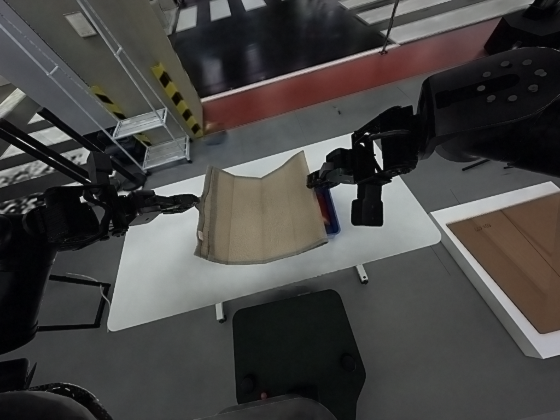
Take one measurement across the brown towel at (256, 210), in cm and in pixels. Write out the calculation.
True size ~ 34.1 cm
Edge pixels: (198, 220), (318, 201)
Size in the image = sqrt((318 - 198)**2 + (220 - 201)**2) = 121 px
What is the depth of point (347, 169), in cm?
35.1
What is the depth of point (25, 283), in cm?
32.0
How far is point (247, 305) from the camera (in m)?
1.336
